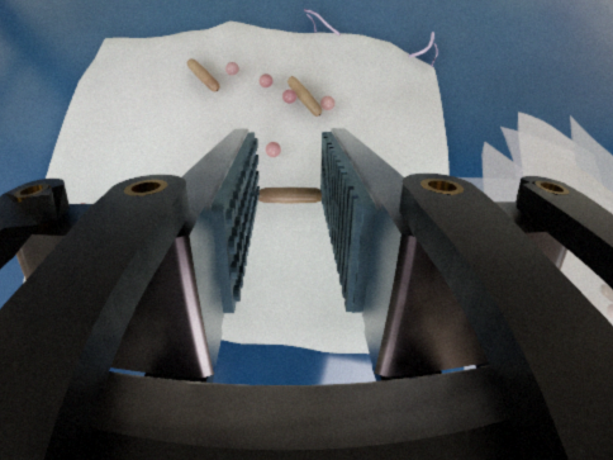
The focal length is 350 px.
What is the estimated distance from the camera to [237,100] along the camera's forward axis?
144 millimetres

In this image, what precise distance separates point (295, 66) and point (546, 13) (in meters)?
0.196

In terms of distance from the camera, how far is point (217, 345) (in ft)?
0.186

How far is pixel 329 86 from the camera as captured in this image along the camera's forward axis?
0.484 feet

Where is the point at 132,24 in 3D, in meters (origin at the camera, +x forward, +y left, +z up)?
(0.155, 0.095, 0.112)

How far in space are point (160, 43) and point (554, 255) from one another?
0.591 feet

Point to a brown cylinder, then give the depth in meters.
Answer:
[310,197], 0.113 meters

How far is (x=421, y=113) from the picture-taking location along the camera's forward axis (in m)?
0.147

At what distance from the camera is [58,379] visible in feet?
0.050

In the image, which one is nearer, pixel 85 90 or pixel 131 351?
pixel 131 351

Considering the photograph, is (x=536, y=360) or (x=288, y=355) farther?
(x=288, y=355)

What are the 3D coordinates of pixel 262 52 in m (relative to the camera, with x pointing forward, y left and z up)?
(0.150, 0.020, 0.083)

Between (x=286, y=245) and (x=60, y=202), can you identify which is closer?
(x=60, y=202)

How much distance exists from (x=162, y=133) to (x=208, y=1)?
0.086m

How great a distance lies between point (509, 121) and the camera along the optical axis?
0.152 m

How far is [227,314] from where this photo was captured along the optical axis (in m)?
0.124

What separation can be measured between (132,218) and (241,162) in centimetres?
4.3

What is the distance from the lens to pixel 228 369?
122mm
